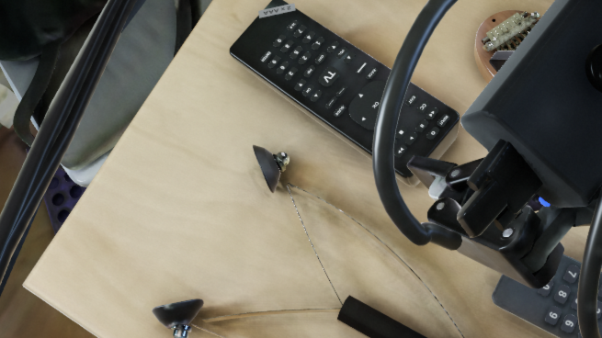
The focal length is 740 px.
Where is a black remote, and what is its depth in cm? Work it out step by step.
Location: (304, 74)
Edge pixels: (298, 108), (345, 40)
Apparent size = sqrt((345 - 298)^2 + (108 - 40)^2) = 83 px
Real size: about 5.6 cm
Depth = focal length * real size / apparent size = 740 * 5.6 / 83 = 49.9 cm
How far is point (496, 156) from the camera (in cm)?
19.4
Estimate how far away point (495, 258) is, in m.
0.300
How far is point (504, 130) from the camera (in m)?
0.192
